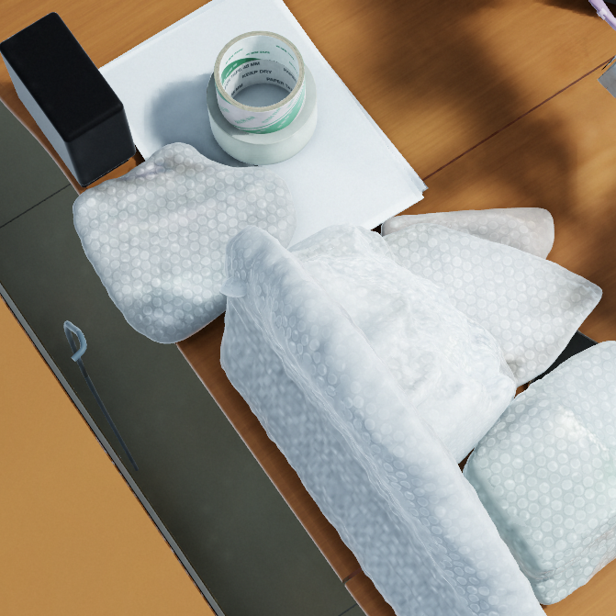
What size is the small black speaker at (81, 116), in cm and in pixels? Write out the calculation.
Real size: about 15.5 cm
Edge pixels: (21, 30), (117, 166)
Size in pixels = sqrt((117 - 21)^2 + (166 - 30)^2) = 166 px
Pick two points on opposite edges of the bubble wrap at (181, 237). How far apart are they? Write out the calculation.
Real size: about 20.6 cm
Edge pixels: (102, 283), (283, 179)
Size in pixels = sqrt((283 - 102)^2 + (283 - 179)^2) = 209 px
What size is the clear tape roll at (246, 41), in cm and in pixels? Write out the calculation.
Real size: about 9.7 cm
Edge pixels: (259, 30), (259, 133)
Size in pixels = 133 - 30 = 103 px
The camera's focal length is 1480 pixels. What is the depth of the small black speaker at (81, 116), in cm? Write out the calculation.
Depth = focal length * real size / size in pixels = 1480 * 15.5 / 166 = 138.2 cm
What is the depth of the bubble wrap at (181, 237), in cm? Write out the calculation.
Depth = focal length * real size / size in pixels = 1480 * 20.6 / 209 = 145.9 cm
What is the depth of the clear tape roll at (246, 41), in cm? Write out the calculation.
Depth = focal length * real size / size in pixels = 1480 * 9.7 / 103 = 139.4 cm
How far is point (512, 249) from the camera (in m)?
1.437
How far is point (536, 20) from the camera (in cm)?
154.1
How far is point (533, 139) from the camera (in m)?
1.507
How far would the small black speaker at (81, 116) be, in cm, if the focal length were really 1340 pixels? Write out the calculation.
Depth = focal length * real size / size in pixels = 1340 * 15.5 / 166 = 125.1 cm
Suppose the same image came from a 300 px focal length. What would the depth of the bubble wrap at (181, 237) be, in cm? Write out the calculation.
Depth = focal length * real size / size in pixels = 300 * 20.6 / 209 = 29.6 cm
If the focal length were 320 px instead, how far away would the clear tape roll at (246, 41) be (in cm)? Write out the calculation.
Depth = focal length * real size / size in pixels = 320 * 9.7 / 103 = 30.1 cm
